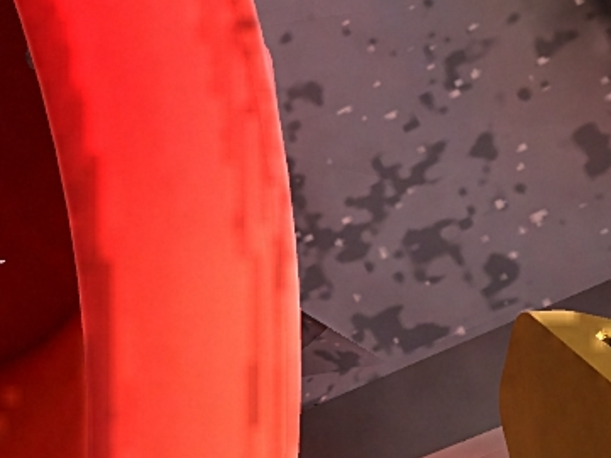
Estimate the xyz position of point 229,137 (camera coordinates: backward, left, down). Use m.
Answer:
(-0.099, 0.008, -0.010)

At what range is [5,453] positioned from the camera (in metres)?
0.309

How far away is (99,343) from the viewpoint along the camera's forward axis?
0.340 ft

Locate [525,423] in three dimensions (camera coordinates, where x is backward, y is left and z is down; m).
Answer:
(-0.097, -0.021, 0.019)

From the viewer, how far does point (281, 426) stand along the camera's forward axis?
106 millimetres

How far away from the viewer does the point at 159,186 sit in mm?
99

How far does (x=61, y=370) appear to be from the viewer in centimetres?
33.8

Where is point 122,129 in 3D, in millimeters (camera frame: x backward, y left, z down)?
(-98, 20, -11)

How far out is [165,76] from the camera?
97 millimetres

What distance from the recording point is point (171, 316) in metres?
0.102

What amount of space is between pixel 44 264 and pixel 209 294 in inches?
12.14

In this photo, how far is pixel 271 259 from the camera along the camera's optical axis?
0.102 meters

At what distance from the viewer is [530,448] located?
96 mm

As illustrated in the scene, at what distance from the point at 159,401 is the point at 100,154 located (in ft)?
0.093
